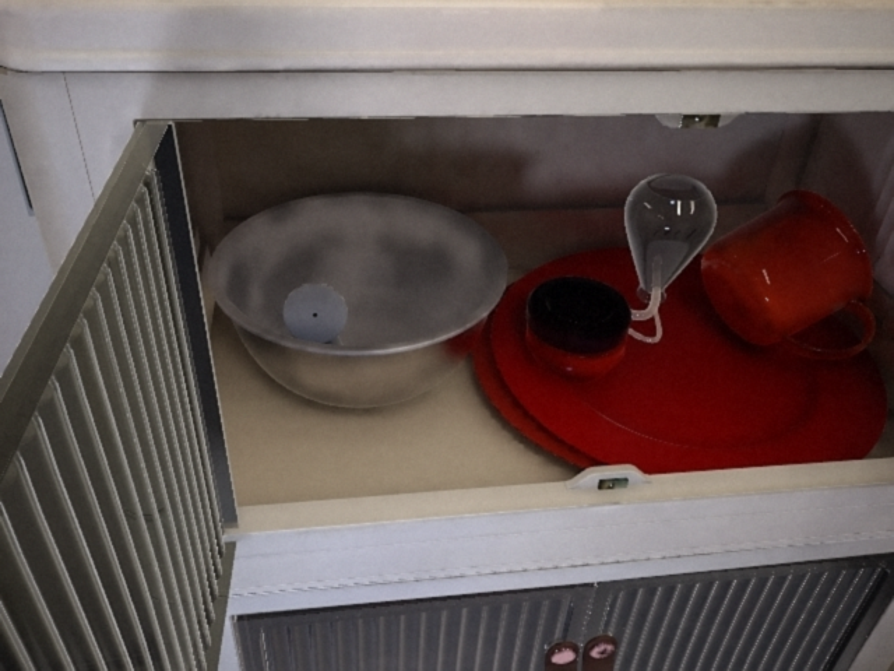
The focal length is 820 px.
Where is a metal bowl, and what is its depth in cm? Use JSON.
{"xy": [449, 273], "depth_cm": 57.7}
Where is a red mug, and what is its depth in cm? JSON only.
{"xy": [798, 267], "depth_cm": 50.9}
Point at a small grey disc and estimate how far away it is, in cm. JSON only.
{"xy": [321, 323], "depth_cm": 46.3}
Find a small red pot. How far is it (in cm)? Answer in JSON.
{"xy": [585, 366], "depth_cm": 50.9}
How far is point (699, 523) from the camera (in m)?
0.427
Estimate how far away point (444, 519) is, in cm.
39.7
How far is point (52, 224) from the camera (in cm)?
27.8
